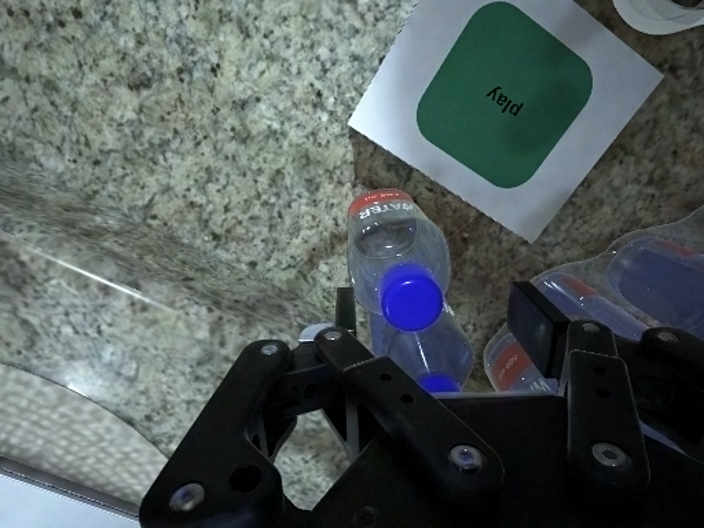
* **less depth (the blue capped water bottle at (380,242) vs the surface at (167,290)):** The blue capped water bottle at (380,242).
* **the surface at (609,80) depth value:** 26.2 centimetres.
* **range the surface at (267,360) to the blue capped water bottle at (380,242):** 12.6 centimetres.
* **the surface at (267,360) camera range:** 10.9 centimetres.
* **camera depth of the surface at (420,308):** 19.1 centimetres.
